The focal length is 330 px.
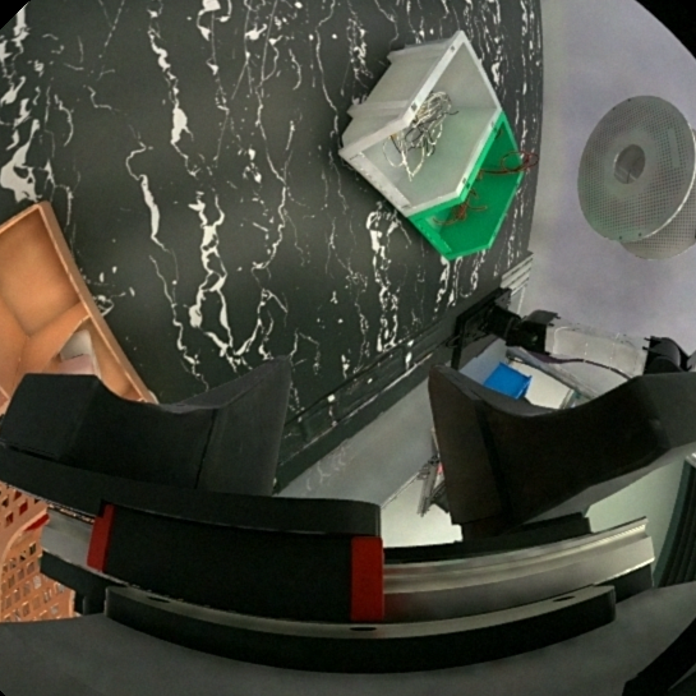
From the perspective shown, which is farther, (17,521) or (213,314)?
(213,314)

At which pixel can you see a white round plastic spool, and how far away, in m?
(649,169), 0.216 m

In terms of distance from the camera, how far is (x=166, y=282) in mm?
240

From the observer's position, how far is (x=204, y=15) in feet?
0.474

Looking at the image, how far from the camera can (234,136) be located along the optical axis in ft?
0.717

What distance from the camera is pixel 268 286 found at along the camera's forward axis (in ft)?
1.020

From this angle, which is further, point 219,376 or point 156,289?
point 219,376

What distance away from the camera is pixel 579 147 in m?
0.533

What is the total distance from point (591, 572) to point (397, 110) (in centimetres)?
30.7

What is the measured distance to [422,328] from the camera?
53.6cm

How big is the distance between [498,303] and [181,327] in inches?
23.22

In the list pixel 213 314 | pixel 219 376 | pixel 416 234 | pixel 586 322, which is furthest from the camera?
pixel 586 322

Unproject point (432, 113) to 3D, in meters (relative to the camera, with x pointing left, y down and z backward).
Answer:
(-0.101, -0.290, -0.331)

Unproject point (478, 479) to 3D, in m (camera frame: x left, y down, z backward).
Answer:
(-0.038, 0.038, -0.087)

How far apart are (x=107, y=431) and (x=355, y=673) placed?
0.141 ft

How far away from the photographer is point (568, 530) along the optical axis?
0.200 feet

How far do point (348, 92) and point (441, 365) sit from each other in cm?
28.4

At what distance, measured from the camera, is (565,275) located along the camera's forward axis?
2.376 feet
